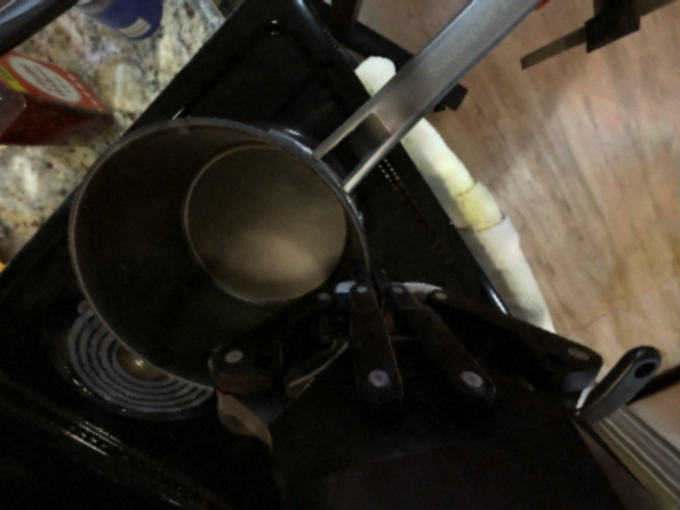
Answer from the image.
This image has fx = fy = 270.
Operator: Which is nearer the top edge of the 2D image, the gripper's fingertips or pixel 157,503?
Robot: The gripper's fingertips are nearer the top of the 2D image than pixel 157,503.
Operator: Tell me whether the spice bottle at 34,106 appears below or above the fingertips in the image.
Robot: The spice bottle at 34,106 appears above the fingertips in the image.
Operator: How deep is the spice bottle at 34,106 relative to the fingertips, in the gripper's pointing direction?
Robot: Still 3 in.
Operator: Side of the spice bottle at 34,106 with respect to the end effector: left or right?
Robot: For the spice bottle at 34,106, it's left.
